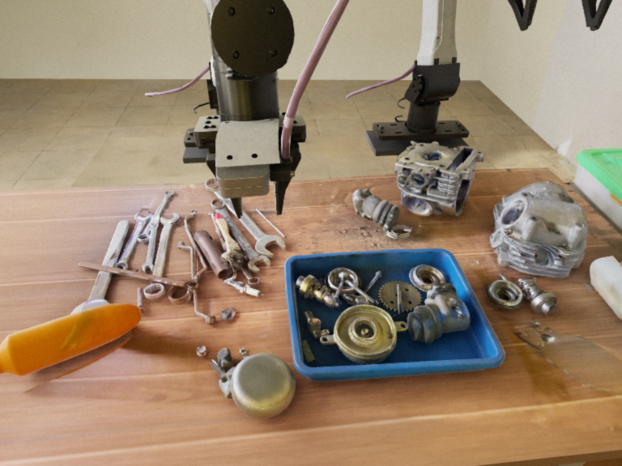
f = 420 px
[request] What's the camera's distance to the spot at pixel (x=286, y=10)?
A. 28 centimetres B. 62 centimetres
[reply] A. 28 centimetres
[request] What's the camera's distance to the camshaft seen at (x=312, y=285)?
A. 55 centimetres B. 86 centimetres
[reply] A. 55 centimetres
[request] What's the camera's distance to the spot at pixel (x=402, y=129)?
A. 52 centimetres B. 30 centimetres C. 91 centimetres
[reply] C. 91 centimetres
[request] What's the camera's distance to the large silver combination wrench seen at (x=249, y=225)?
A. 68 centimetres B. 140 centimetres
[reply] A. 68 centimetres
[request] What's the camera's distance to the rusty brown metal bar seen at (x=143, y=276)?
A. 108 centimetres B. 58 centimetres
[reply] B. 58 centimetres
